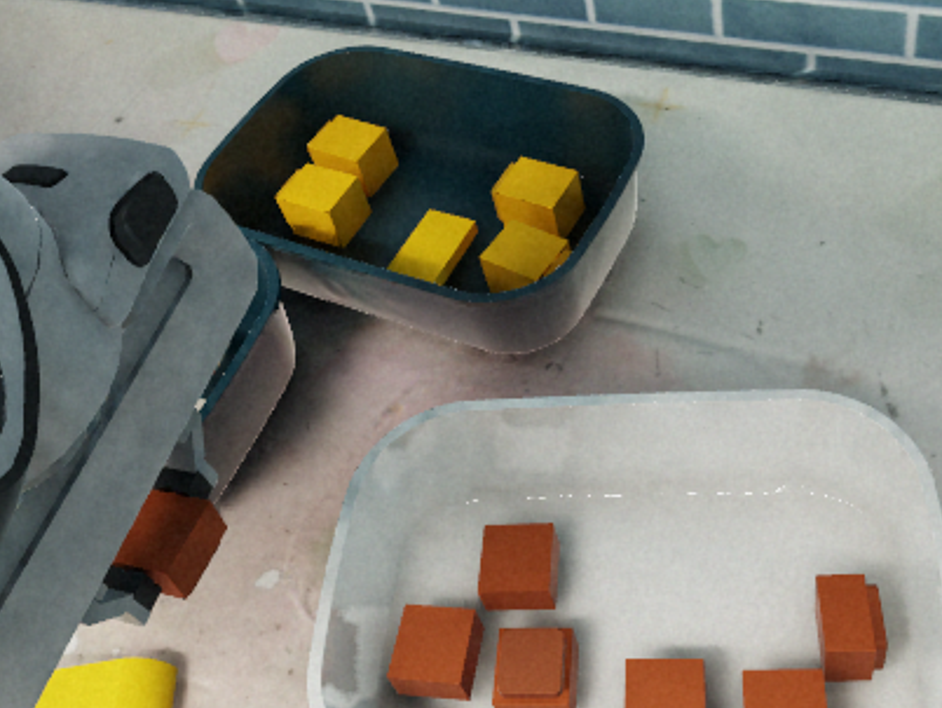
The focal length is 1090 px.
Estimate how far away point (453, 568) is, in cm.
50.4
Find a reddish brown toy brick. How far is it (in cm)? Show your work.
Pixel: (844, 606)
Edge pixels: (851, 574), (851, 681)
Apparent span = 681 - 574 = 107 px
Real span: about 4.3 cm
Distance from the camera = focal length * real span / apparent span = 1090 * 4.3 / 107 = 43.8 cm
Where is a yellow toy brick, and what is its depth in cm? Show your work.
Pixel: (333, 219)
Edge pixels: (278, 191), (367, 217)
Apparent span = sqrt((367 - 278)^2 + (217 - 191)^2) = 93 px
Real span: about 5.5 cm
Distance from the camera = focal length * real span / apparent span = 1090 * 5.5 / 93 = 64.5 cm
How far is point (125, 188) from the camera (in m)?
0.334
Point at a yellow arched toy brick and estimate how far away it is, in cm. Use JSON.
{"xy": [111, 692], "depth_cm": 46.5}
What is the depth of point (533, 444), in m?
0.500
